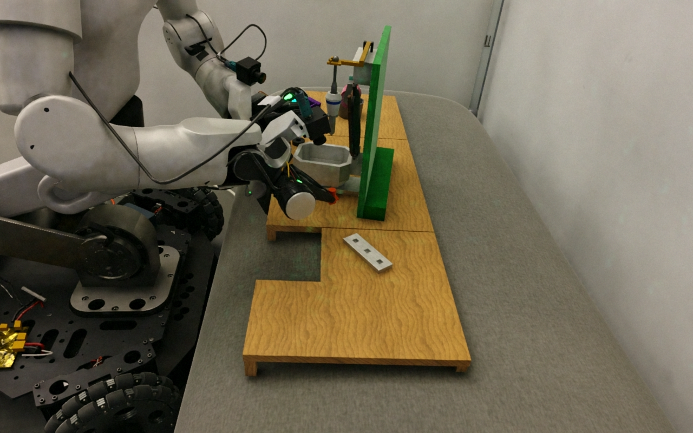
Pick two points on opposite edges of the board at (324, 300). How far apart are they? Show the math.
Physical size ~ 24.6 cm
Edges: (251, 302), (453, 298)
Apparent size = sqrt((453 - 251)**2 + (302 - 298)**2) = 202 px
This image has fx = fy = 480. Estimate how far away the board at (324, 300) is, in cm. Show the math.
Distance from the camera = focal length * physical size / apparent size = 480 * 24.6 / 202 = 58.5 cm
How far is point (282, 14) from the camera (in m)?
1.348
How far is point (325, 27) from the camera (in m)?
1.370
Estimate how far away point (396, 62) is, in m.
1.427
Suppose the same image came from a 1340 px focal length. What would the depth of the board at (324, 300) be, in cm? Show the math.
Distance from the camera = focal length * physical size / apparent size = 1340 * 24.6 / 202 = 163.2 cm
